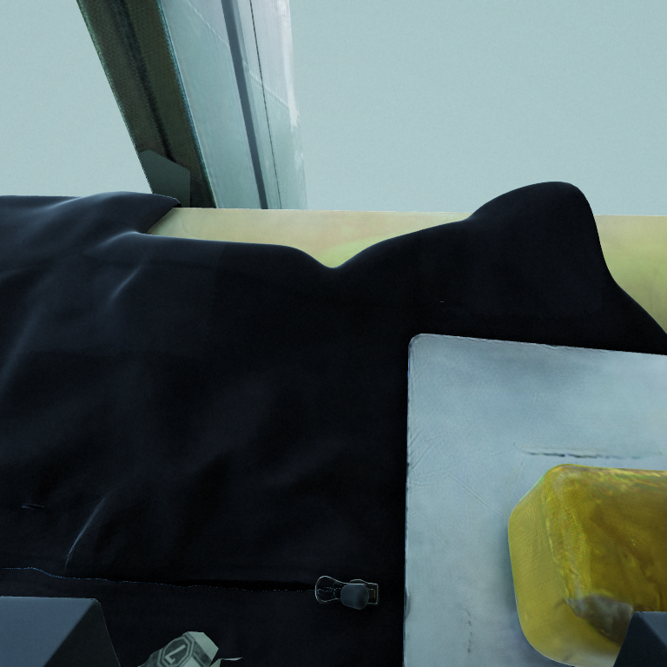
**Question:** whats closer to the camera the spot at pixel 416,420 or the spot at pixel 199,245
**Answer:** The spot at pixel 416,420

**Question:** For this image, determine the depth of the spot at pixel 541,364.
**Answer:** Approx. 26.3 centimeters

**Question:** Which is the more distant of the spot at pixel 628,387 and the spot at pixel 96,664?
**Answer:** The spot at pixel 628,387

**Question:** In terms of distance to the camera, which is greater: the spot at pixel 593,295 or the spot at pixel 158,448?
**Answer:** The spot at pixel 593,295

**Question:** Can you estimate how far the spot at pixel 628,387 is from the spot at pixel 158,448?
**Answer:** Approx. 25.9 centimeters

